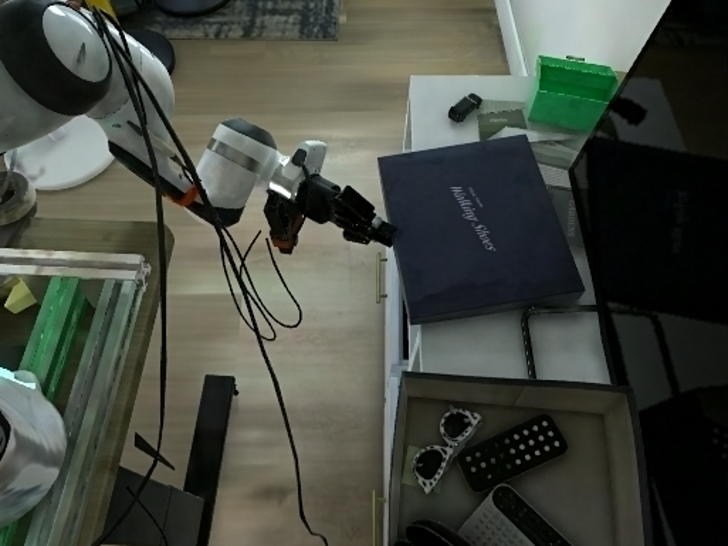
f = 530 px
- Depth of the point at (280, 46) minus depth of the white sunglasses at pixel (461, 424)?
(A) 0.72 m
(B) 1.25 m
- (B)
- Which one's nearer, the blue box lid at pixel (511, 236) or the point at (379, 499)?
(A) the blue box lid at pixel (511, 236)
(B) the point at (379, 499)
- (A)
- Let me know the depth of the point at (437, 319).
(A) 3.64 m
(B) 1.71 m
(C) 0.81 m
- (C)
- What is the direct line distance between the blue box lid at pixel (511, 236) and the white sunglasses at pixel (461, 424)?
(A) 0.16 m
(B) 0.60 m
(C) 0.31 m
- (C)
